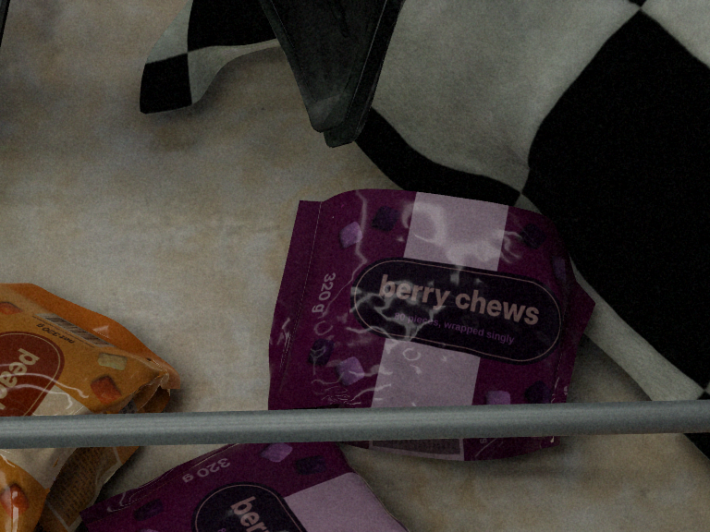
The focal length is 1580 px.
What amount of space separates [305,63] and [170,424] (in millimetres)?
153

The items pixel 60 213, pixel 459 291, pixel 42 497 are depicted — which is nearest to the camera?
pixel 42 497

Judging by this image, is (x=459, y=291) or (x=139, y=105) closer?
(x=459, y=291)

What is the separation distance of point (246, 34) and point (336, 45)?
39.3cm

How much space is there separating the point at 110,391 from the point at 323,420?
0.36 m

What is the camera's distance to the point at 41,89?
0.99 meters

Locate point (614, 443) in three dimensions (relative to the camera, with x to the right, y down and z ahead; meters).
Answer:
(0.142, 0.098, 0.868)

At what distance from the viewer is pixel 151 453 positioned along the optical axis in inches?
34.03

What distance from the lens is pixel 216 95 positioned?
992 millimetres

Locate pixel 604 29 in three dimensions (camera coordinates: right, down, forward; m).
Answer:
(0.128, -0.121, 0.811)

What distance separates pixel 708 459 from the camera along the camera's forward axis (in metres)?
0.85

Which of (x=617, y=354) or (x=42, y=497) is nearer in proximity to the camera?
(x=42, y=497)

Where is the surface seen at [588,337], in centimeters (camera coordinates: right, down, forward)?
(13.3, 4.1, 90.2)

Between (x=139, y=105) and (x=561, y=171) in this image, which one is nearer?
(x=561, y=171)

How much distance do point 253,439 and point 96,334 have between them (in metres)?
0.41

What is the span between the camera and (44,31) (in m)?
1.02

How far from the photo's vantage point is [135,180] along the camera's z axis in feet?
3.15

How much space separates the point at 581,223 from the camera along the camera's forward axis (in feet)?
2.79

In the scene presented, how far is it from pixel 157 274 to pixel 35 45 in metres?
0.20

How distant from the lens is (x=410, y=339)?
83.3 cm

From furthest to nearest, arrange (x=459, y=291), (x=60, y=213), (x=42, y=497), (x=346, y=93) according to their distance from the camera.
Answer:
(x=60, y=213) → (x=459, y=291) → (x=42, y=497) → (x=346, y=93)

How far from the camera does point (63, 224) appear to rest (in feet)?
3.09

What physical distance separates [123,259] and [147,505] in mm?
175
